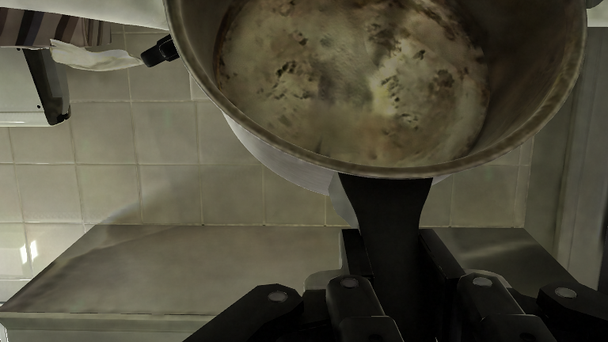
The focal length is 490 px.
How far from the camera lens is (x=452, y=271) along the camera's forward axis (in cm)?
13.6

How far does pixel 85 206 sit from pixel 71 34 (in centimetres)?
38.1

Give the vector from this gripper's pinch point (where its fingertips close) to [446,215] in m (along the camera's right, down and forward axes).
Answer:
(0.222, 0.050, 0.696)

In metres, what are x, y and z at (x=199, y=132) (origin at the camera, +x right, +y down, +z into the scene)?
(-0.180, -0.066, 0.844)

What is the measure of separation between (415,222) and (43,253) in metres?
0.924

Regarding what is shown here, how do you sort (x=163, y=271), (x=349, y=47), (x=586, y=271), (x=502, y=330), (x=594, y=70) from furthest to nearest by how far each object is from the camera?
(x=586, y=271) > (x=594, y=70) > (x=163, y=271) > (x=349, y=47) > (x=502, y=330)

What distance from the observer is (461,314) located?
0.411 feet

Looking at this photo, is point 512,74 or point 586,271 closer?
point 512,74

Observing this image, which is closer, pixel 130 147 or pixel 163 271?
pixel 163 271

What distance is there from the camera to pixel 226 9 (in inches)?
9.31

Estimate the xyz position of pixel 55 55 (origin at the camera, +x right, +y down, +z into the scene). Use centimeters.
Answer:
(-31.3, -14.6, 62.0)

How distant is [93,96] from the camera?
83.5 centimetres

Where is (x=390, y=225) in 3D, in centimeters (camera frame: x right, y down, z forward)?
(2.8, 1.8, 16.1)

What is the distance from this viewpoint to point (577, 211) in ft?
2.783

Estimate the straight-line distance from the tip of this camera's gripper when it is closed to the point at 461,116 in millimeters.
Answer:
96

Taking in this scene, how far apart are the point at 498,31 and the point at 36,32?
562 millimetres

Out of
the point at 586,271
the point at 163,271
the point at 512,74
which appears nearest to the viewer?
the point at 512,74

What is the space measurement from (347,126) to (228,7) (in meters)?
0.082

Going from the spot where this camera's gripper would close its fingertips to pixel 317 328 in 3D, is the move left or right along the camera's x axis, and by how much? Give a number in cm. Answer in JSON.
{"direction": "left", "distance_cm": 2.5}

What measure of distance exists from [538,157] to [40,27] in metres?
0.776

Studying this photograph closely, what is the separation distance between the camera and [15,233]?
90.6 centimetres

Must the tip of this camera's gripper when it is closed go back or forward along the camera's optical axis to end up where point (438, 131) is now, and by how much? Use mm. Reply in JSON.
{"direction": "forward", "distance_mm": 60}

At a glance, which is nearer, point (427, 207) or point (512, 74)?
point (512, 74)

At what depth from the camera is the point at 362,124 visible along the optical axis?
22.9 cm

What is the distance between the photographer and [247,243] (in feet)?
2.662

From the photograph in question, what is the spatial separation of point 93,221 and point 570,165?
83.6 centimetres

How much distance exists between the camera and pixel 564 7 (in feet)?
0.644
